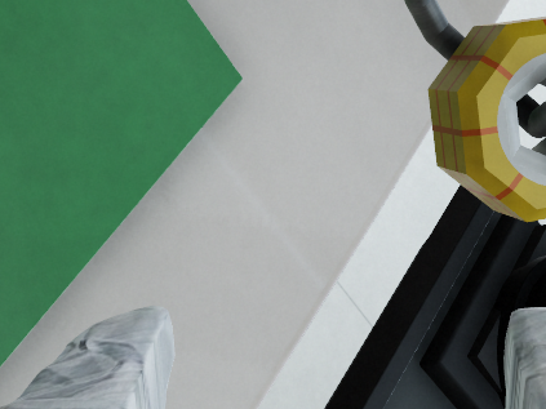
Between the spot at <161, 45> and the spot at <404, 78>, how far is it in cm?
10.6cm.

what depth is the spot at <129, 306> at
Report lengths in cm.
30.3cm.

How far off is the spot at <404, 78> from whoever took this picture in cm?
38.6cm.

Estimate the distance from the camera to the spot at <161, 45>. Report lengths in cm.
30.8cm.

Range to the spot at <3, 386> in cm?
27.7cm.

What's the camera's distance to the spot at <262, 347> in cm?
33.2cm.

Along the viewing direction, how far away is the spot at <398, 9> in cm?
38.7cm.

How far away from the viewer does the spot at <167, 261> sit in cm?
31.3cm.

